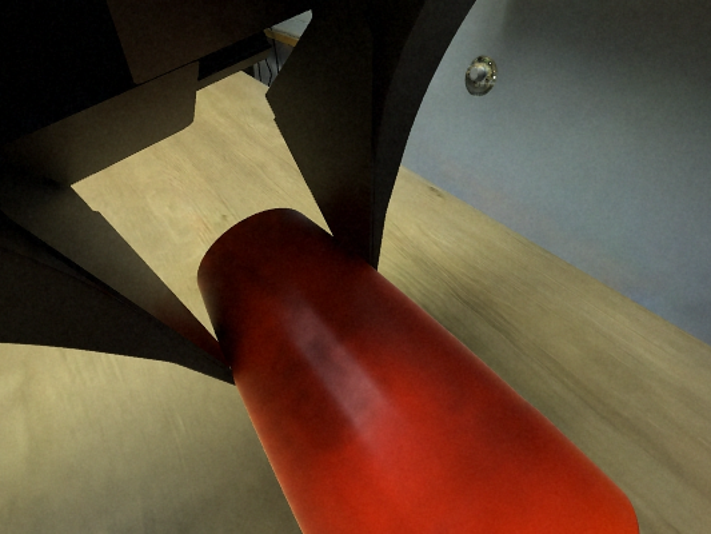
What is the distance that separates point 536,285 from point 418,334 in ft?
0.902

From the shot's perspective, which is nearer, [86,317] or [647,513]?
[86,317]

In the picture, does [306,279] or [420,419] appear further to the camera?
[306,279]

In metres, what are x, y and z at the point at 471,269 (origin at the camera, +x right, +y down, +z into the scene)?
(0.110, 0.002, 0.337)

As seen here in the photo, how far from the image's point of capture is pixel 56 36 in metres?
0.061

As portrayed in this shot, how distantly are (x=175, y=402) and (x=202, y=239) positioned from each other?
0.165 m

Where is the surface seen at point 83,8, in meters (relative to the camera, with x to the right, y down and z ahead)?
(-0.049, -0.046, 0.062)

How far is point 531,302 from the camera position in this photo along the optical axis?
30.9 centimetres

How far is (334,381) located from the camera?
0.290 feet

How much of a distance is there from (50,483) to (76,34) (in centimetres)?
20.4

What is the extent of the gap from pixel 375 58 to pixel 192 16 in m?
0.032

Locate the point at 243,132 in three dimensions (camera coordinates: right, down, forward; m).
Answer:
(-0.175, -0.209, 0.545)

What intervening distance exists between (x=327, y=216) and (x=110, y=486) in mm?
169

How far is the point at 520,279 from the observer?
333mm

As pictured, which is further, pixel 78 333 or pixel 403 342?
pixel 403 342

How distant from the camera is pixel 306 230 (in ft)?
0.398

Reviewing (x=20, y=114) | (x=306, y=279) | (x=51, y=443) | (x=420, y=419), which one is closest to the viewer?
(x=20, y=114)

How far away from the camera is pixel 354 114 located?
8.3 centimetres

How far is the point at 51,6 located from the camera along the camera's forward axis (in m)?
0.058

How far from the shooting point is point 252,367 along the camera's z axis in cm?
10.0

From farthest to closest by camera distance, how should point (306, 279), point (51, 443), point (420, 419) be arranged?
point (51, 443)
point (306, 279)
point (420, 419)

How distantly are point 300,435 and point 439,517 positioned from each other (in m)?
0.036

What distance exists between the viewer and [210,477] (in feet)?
0.579
